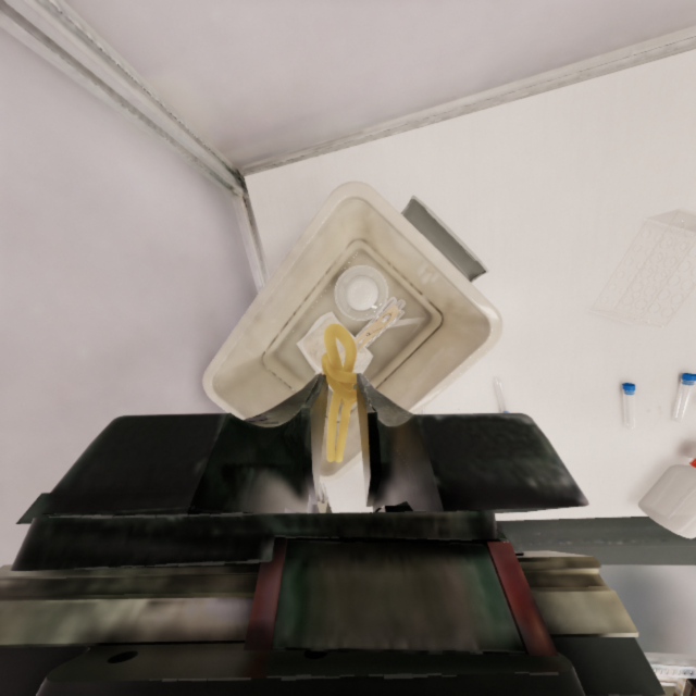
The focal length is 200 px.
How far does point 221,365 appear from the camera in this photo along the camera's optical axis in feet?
0.779

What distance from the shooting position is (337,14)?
0.612 ft

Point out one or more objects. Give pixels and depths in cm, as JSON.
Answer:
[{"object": "clear well plate", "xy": [680, 233], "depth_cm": 25.3}, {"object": "small white cup", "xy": [363, 296], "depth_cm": 24.5}, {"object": "blue capped test tube", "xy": [681, 412], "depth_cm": 32.9}]

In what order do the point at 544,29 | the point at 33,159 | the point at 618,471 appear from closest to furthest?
the point at 33,159 → the point at 544,29 → the point at 618,471

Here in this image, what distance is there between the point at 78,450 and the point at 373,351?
1.079 ft

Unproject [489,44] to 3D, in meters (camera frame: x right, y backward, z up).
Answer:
(0.164, -0.233, 0.351)

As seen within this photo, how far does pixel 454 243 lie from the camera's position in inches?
7.79

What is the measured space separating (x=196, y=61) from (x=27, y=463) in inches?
14.48

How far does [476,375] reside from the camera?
0.357 metres

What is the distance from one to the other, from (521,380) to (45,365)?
55.3 cm

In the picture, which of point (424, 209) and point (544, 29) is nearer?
point (424, 209)

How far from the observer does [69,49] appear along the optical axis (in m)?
0.152

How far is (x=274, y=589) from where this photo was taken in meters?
0.022

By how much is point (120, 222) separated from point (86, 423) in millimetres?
184

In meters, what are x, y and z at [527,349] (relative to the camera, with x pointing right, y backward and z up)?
(0.301, -0.338, -0.003)

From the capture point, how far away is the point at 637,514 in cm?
39.3

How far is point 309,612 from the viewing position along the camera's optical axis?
0.83 inches

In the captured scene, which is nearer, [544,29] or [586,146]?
[544,29]
